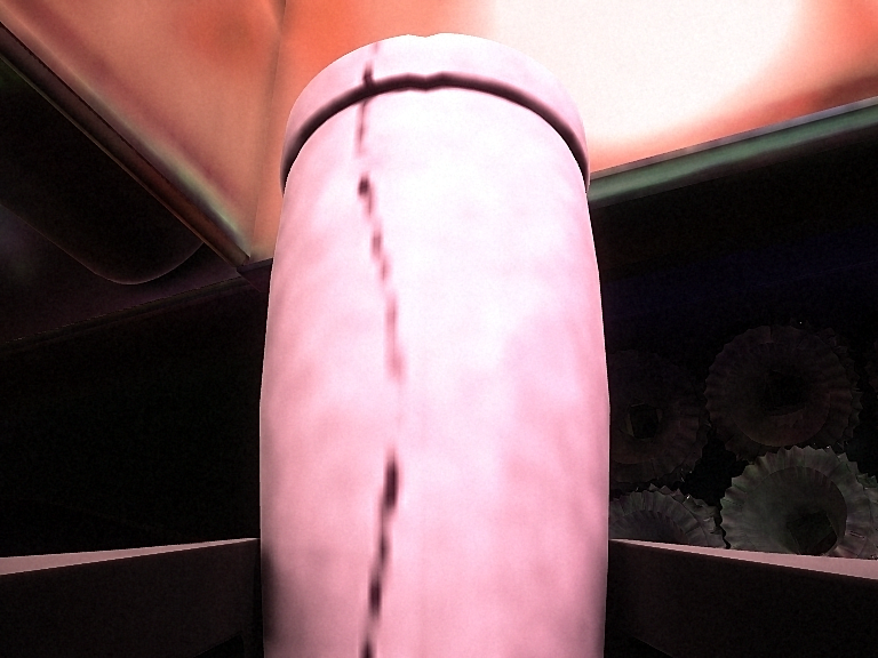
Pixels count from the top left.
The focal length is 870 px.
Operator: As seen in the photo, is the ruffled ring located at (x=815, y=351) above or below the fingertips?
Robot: Above.
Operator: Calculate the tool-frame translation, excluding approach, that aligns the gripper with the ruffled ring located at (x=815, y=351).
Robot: 16.3 centimetres to the right / 2.1 centimetres down.
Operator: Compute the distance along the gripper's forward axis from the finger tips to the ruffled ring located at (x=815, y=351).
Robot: 26.4 centimetres.
